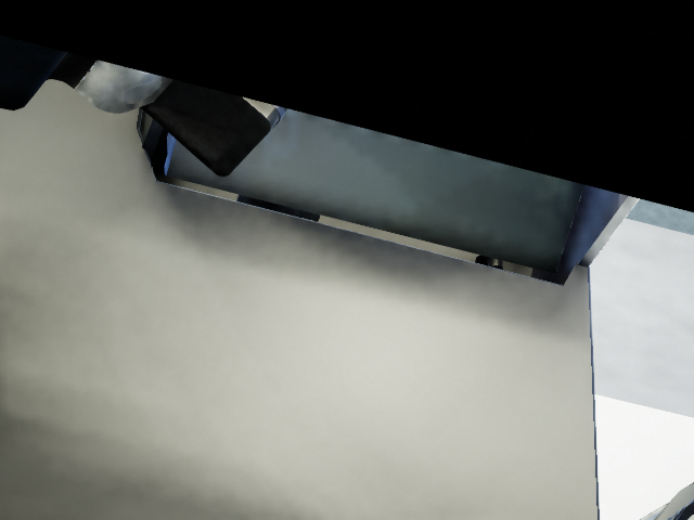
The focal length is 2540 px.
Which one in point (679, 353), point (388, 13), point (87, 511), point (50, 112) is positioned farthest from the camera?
point (679, 353)

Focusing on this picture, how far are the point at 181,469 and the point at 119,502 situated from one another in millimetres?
18

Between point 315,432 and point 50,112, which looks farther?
point 50,112

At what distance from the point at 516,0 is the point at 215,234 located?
413 millimetres

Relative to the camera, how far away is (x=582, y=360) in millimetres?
621

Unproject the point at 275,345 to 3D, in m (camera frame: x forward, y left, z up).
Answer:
(0.593, 0.017, -0.020)

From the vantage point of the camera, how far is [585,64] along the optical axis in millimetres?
207

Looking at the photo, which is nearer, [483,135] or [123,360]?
[483,135]

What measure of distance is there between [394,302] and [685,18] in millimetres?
413

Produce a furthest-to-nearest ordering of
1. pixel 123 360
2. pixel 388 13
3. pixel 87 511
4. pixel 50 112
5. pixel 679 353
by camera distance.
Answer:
pixel 679 353 → pixel 50 112 → pixel 123 360 → pixel 87 511 → pixel 388 13

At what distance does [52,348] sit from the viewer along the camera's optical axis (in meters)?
0.571

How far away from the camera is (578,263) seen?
25.43 inches

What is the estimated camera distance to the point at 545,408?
0.605 metres

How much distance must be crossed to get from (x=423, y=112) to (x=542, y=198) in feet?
1.425

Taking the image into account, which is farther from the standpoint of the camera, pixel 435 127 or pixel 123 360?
pixel 123 360

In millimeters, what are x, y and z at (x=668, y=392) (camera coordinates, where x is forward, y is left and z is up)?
(2443, -309, -128)

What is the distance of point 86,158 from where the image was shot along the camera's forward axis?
619 mm

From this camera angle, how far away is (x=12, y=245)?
0.590 meters

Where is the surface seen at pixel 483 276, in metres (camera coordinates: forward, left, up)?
(0.632, -0.034, -0.004)

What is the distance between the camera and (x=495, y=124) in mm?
212

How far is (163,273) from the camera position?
59.9 cm

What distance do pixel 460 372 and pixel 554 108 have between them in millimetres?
396

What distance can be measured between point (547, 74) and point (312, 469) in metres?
0.366
